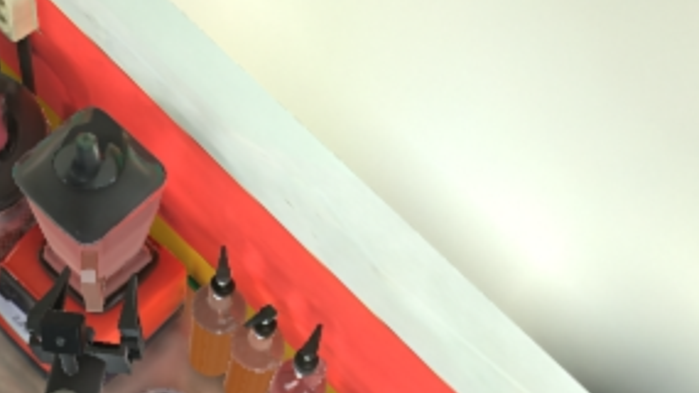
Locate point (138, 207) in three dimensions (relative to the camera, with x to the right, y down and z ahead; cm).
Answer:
(-24.0, 1.2, 140.1)

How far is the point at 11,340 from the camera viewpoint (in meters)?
1.702

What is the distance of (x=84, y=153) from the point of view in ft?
4.344

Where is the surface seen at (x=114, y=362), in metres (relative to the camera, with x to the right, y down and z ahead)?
(-0.248, 0.174, 1.302)

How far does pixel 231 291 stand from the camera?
1.509 metres

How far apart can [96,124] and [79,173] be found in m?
0.072

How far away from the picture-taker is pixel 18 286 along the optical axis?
1.610m

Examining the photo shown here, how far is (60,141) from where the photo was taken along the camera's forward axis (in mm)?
1397

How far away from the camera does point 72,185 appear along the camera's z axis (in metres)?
1.367

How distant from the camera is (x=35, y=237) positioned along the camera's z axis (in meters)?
1.629

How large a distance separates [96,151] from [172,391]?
49.4cm

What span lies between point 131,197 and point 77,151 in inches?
3.61

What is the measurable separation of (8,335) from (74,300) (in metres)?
0.158

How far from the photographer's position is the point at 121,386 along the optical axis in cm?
173.0
